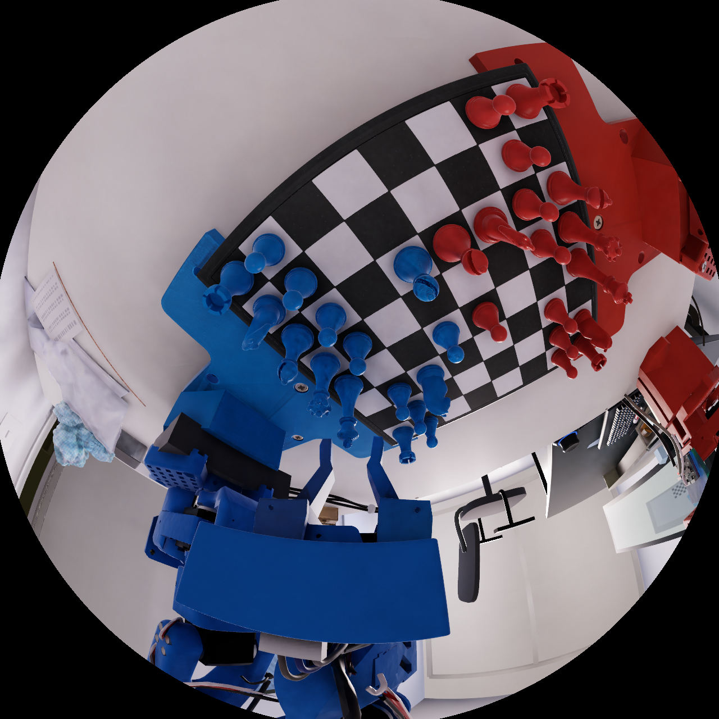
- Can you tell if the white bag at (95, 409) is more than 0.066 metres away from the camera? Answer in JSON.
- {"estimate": true}
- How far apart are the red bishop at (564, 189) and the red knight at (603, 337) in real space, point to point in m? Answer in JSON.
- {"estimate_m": 0.088}
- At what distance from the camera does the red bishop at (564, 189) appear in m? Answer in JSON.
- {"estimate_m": 0.065}
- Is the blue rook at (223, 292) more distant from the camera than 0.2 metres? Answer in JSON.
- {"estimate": false}
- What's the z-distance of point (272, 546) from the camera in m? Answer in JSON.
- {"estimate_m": 0.031}
